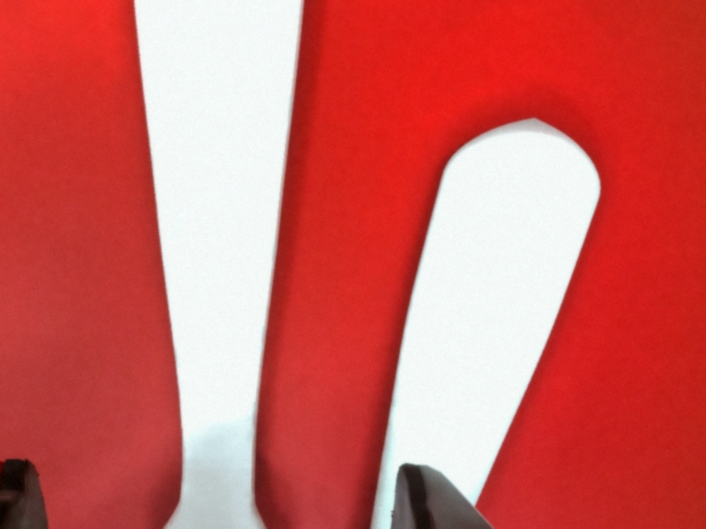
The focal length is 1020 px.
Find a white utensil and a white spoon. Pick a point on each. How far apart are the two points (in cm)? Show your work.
White utensil: at (204, 127), depth ≈ 13.6 cm
White spoon: at (468, 299), depth ≈ 14.5 cm
Difference in the image plane ≈ 4.4 cm
Depth difference = 14.5 - 13.6 = 0.9 cm
Total distance = √(difference in the image plane² + depth difference²) = √(4.4² + 0.9²) = 4.5 cm
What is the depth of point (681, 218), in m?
0.146
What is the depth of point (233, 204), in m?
0.141
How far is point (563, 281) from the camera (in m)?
0.145
